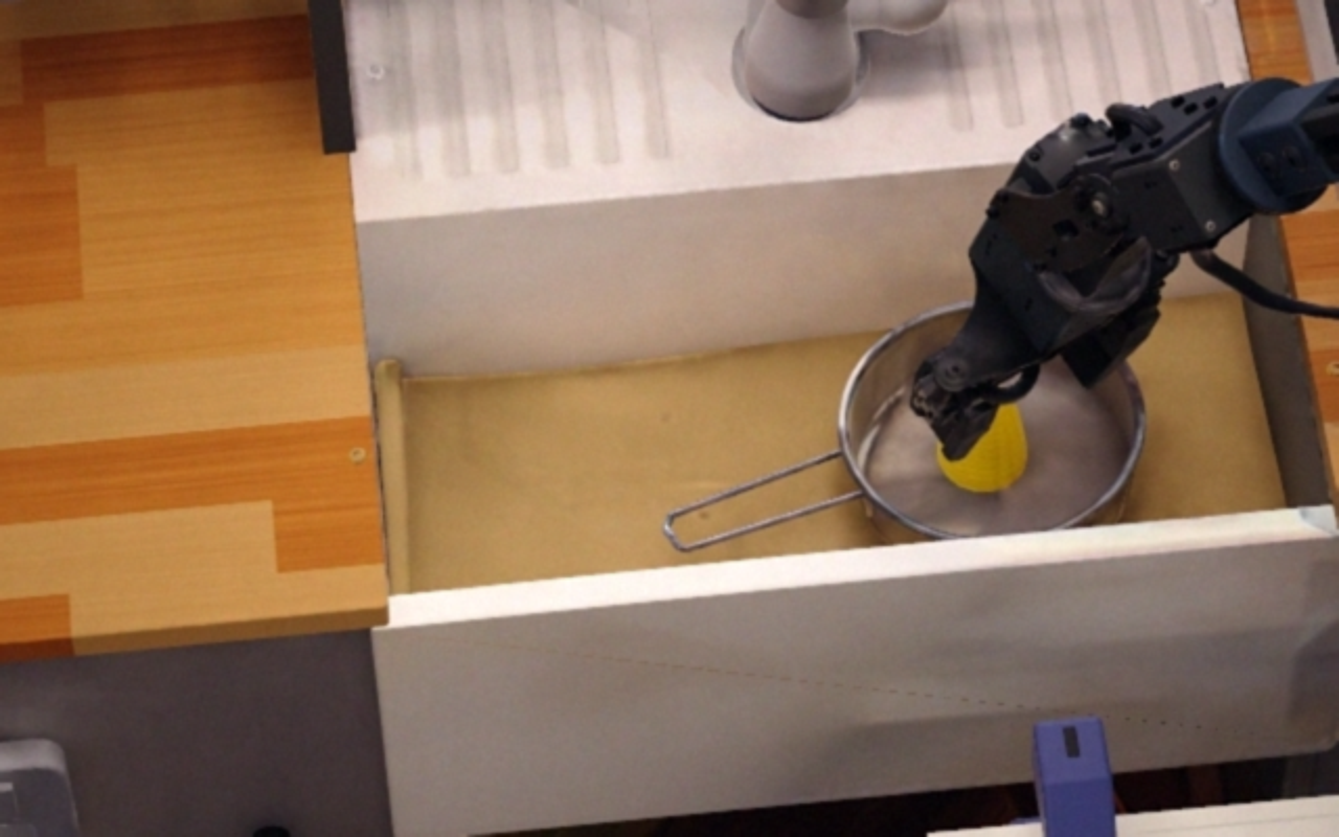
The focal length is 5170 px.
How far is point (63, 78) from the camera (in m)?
1.840
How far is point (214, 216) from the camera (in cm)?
180.5
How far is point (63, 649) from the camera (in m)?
1.713
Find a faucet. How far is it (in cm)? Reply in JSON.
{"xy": [789, 84], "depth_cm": 163.7}
